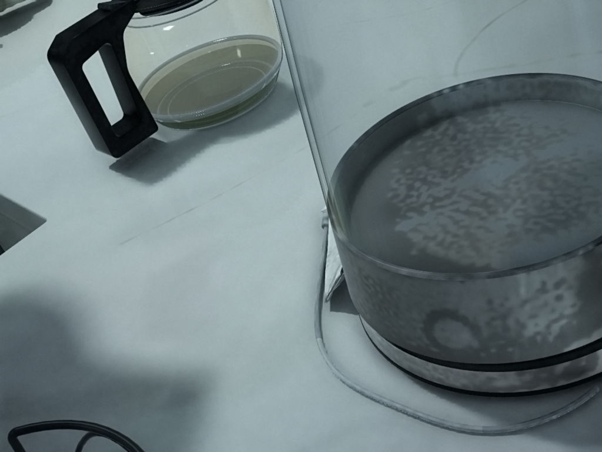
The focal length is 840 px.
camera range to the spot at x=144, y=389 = 17.0 in
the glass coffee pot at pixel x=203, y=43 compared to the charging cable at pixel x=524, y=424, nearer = the charging cable
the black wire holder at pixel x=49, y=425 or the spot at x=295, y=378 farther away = the spot at x=295, y=378
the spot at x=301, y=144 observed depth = 22.7 in
